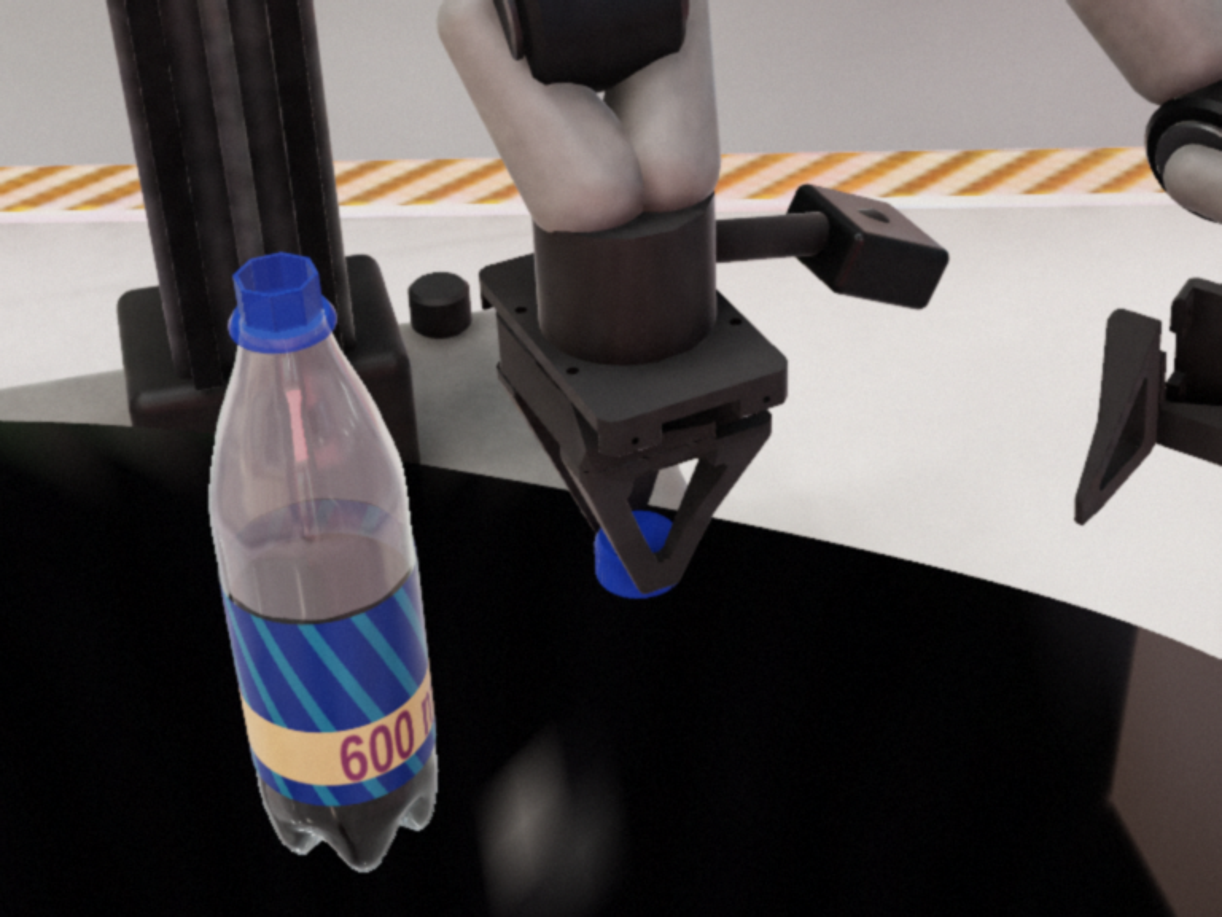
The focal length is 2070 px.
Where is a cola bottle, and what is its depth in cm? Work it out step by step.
Location: (355, 586)
Edges: (219, 578), (416, 547)
Apparent size = sqrt((416 - 219)**2 + (578 - 547)**2) = 199 px
Actual size ~ 6.2 cm
Depth = focal length * actual size / apparent size = 2070 * 6.2 / 199 = 64.5 cm
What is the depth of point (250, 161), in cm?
109.3
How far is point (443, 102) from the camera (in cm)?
203.9
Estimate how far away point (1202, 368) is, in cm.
80.7
